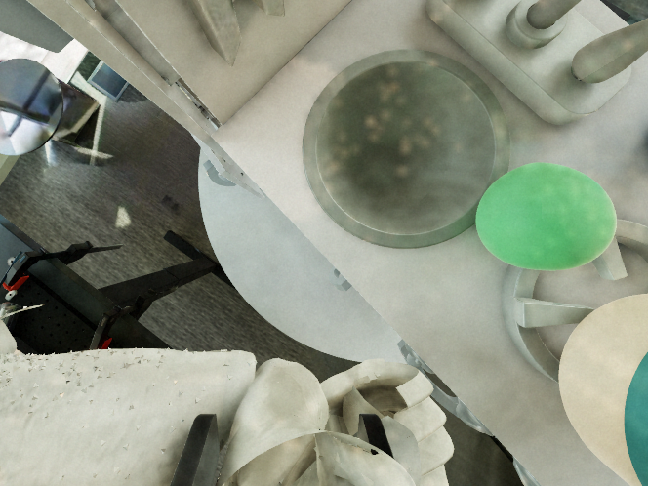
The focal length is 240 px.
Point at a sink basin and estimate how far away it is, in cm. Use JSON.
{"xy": [377, 178], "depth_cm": 26.3}
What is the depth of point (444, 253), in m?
0.196
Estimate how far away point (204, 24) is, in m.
0.120
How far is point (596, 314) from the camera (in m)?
0.153
